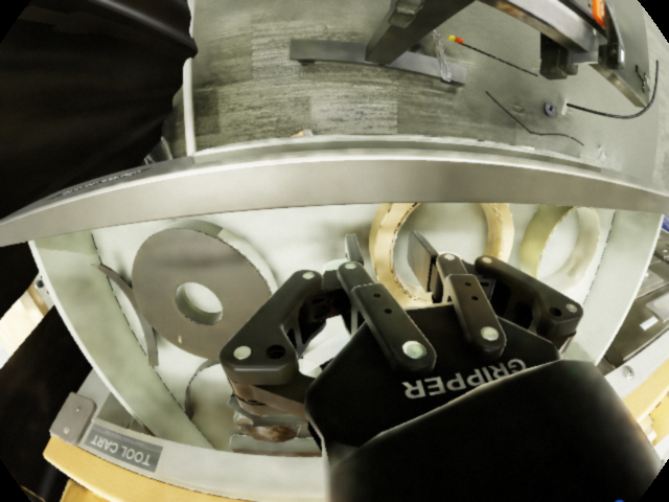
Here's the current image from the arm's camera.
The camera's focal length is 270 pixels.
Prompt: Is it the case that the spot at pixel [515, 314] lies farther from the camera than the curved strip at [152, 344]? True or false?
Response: False.

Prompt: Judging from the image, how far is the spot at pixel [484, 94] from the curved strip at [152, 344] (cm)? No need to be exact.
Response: 119 cm.

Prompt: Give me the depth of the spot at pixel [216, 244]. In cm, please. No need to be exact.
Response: 15 cm.

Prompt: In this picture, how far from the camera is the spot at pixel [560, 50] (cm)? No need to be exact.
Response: 18 cm.

